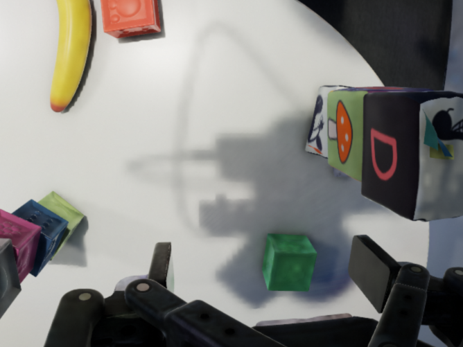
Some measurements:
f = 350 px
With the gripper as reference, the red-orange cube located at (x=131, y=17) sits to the left.
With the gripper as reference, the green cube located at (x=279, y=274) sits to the right.
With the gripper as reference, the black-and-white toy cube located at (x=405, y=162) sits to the right.
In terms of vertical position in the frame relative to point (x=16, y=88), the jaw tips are further down.
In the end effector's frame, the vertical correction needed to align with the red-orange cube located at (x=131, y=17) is 156 mm up.
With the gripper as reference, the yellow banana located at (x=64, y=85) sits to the left.
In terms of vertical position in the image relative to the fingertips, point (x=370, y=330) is further down.
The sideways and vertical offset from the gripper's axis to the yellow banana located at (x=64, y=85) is 174 mm left and 90 mm up.
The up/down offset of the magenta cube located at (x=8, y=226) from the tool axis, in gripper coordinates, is 43 mm down.
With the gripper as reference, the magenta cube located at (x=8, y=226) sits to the left.
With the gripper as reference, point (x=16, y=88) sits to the left.
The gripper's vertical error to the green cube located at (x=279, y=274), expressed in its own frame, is 133 mm down.
